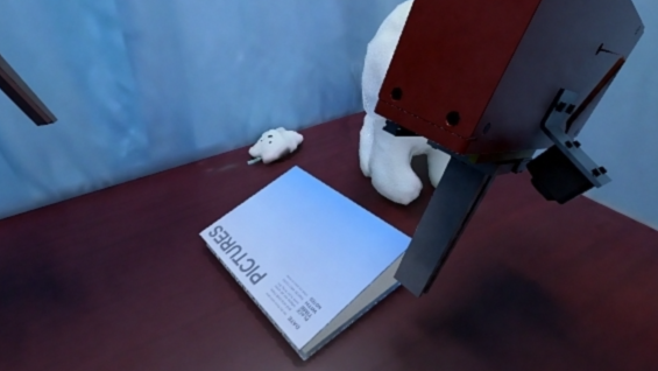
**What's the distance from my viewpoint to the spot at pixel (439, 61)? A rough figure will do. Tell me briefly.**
Roughly 14 centimeters from the viewpoint.

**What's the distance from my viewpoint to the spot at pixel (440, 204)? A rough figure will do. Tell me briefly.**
Roughly 22 centimeters from the viewpoint.

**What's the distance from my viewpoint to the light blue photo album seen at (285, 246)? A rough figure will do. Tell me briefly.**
Roughly 31 centimeters from the viewpoint.

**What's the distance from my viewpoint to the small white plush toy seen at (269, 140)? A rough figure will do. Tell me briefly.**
Roughly 48 centimeters from the viewpoint.

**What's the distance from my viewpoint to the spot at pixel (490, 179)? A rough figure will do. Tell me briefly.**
Roughly 21 centimeters from the viewpoint.

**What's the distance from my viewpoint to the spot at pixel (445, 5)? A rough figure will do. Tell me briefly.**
Roughly 13 centimeters from the viewpoint.

